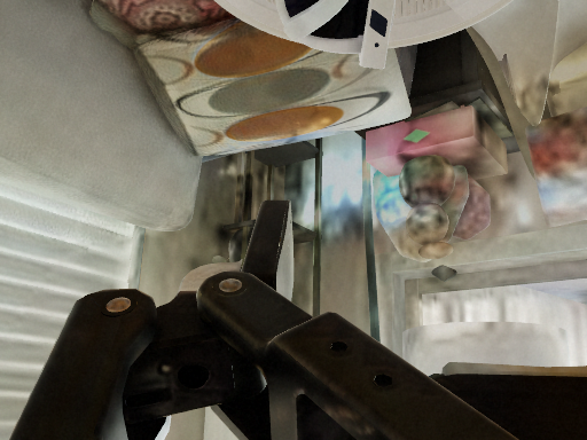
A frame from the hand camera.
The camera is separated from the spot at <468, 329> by one hundred twenty-eight centimetres.
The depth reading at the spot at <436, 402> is eight centimetres.
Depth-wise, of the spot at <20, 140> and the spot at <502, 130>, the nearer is the spot at <20, 140>.
